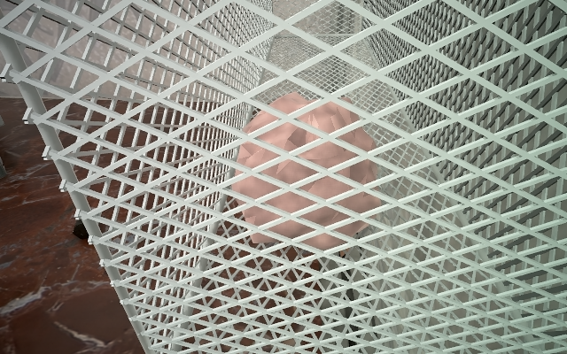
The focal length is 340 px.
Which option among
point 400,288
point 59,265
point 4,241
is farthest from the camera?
point 4,241

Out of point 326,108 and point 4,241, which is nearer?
point 326,108

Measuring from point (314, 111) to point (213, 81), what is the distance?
0.06 m

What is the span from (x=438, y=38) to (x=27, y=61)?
2.622ft

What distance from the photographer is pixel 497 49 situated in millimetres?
102

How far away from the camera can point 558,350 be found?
67mm

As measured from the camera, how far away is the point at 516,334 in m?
0.07

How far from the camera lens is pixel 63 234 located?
385 millimetres

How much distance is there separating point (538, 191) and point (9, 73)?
105mm

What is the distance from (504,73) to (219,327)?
10.1 cm

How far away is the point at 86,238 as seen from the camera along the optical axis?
14.82 inches

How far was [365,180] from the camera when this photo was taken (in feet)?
0.29

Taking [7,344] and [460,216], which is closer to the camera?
[460,216]

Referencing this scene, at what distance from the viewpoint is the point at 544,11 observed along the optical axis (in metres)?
0.12

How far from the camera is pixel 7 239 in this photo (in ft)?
1.24

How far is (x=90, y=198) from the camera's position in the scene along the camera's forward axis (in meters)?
0.43

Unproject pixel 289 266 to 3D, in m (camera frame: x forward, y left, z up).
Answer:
(0.055, -0.001, -0.014)

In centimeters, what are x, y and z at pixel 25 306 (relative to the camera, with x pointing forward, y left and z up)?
(31.3, 23.6, -11.9)

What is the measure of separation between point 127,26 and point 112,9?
34 millimetres

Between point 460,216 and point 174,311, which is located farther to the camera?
point 460,216

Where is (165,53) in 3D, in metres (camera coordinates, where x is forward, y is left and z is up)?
(0.653, 0.226, 0.236)

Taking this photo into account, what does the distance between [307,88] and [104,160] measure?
53.5cm

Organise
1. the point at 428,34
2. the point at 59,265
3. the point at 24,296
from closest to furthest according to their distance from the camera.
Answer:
the point at 428,34
the point at 24,296
the point at 59,265
